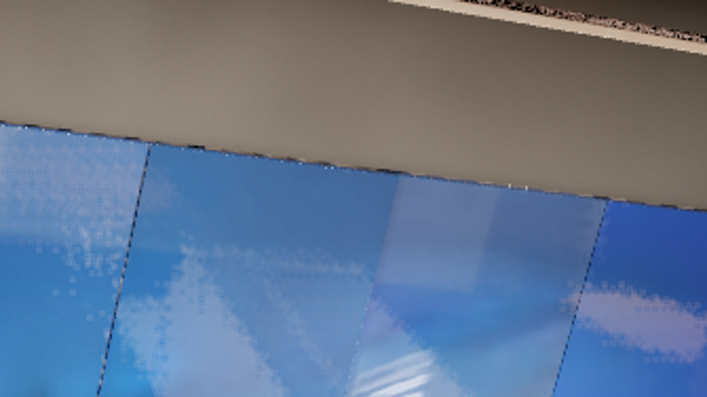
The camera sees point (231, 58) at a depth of 2.57 m.
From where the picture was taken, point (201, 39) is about 2.54 m away.
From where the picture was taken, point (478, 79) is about 2.76 m away.
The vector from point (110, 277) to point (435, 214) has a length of 0.59 m.
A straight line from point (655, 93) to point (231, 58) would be 0.82 m long.
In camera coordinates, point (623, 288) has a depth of 3.00 m.
